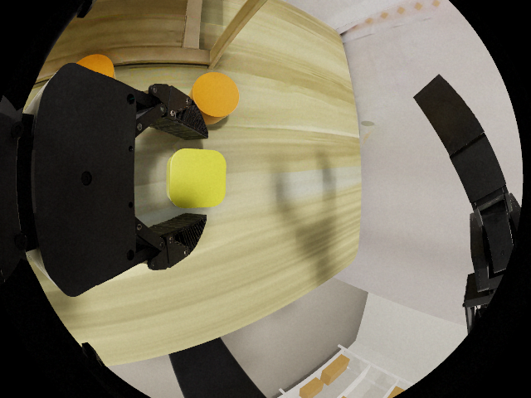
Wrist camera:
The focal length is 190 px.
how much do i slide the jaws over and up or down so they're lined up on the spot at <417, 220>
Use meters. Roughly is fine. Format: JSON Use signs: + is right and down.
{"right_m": 0.38, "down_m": 0.09}
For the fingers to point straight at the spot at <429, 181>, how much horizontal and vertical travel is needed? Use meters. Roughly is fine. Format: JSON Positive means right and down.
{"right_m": 0.39, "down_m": 0.00}
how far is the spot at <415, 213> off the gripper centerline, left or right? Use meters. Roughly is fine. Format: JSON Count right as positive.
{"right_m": 0.38}
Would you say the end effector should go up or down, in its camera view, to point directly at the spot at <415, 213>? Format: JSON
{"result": "down"}
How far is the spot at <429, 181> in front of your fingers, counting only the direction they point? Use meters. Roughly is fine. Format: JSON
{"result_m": 0.17}
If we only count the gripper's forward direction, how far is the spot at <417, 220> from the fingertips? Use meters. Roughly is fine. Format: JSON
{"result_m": 0.19}
